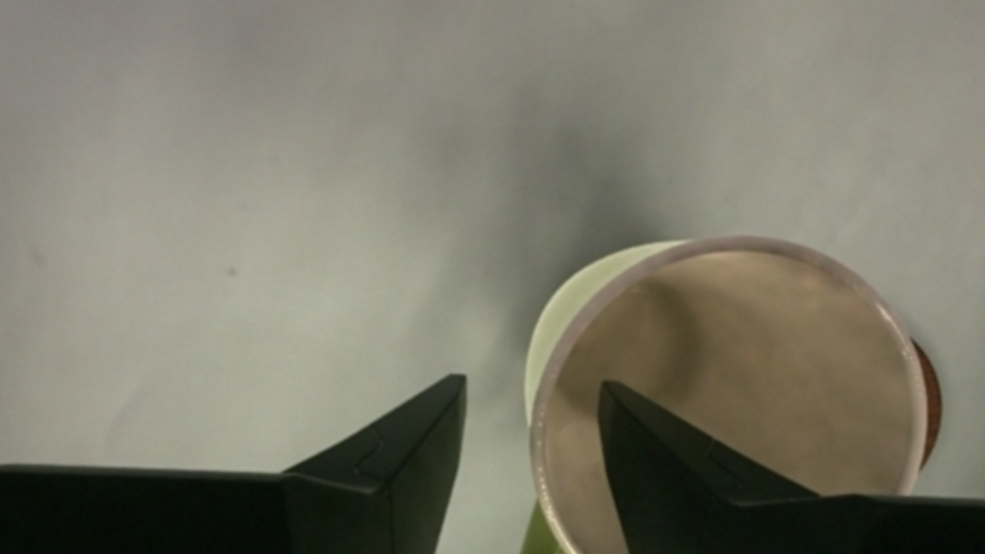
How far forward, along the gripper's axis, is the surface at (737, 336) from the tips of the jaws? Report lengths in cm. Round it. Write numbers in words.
Five centimetres
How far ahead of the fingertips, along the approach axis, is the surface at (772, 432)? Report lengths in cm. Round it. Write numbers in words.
Two centimetres
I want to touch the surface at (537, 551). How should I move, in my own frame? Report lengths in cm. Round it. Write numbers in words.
Right by zero centimetres; down by seven centimetres; forward by two centimetres
